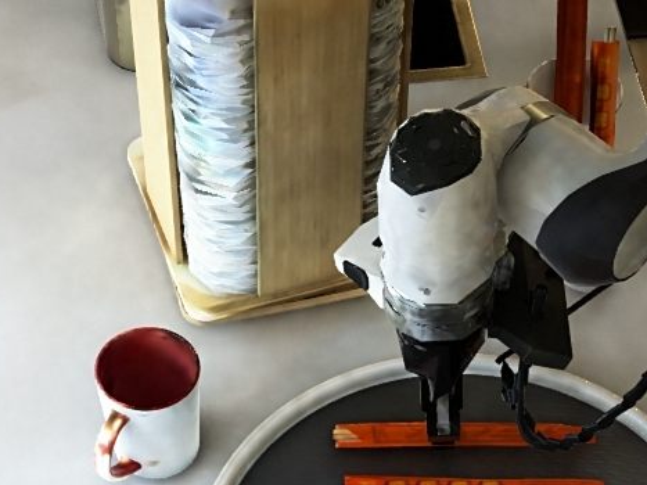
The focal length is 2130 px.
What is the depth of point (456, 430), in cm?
171.5
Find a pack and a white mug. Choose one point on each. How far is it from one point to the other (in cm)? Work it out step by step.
Pack: pixel (506, 433), depth ≈ 182.2 cm
White mug: pixel (135, 403), depth ≈ 184.8 cm
Gap in the image plane ≈ 32.2 cm
Depth gap = 184.8 − 182.2 = 2.6 cm
Total distance = √(gap in the image plane² + depth gap²) = √(32.2² + 2.6²) = 32.3 cm
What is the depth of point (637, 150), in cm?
157.3
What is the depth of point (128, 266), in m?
1.964
